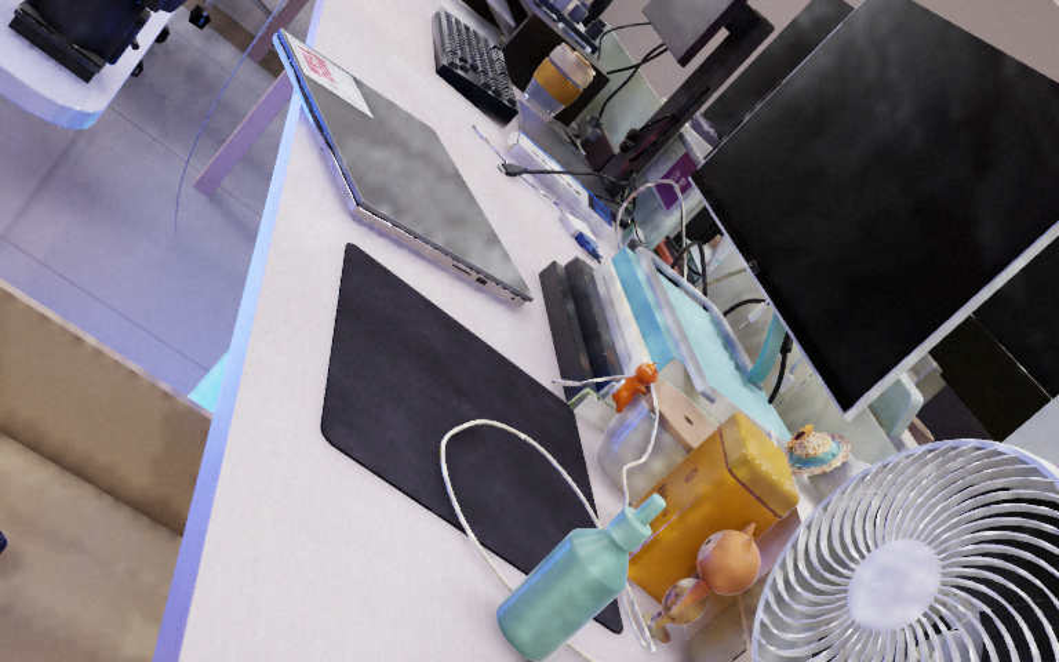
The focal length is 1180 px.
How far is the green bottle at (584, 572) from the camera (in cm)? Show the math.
Physical span ≈ 12.1 cm
Edge pixels: (511, 646), (661, 496)
Span in the image = sqrt((661 - 511)^2 + (646 - 496)^2) = 212 px
Depth = focal length * physical span / span in the image = 1180 * 12.1 / 212 = 67.3 cm
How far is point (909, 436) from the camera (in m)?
1.45
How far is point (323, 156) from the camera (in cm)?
106.6
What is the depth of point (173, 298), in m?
2.29
